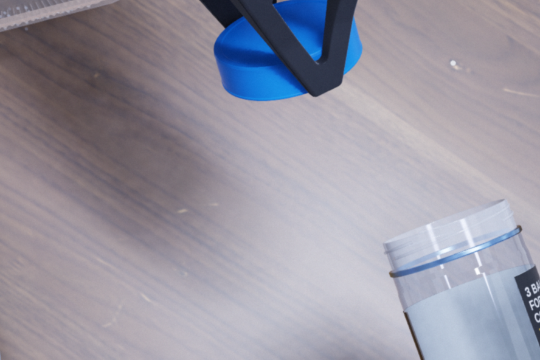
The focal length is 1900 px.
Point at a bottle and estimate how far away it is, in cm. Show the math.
Position in the image: (482, 315)
Edges: (408, 324), (539, 276)
Apparent span = √((539 − 408)² + (324 − 276)²) = 140 px
True span ≈ 6.2 cm
Depth = focal length × true span / apparent span = 1900 × 6.2 / 140 = 84.1 cm
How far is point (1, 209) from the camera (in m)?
1.070
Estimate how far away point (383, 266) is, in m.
1.065
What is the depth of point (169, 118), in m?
1.085
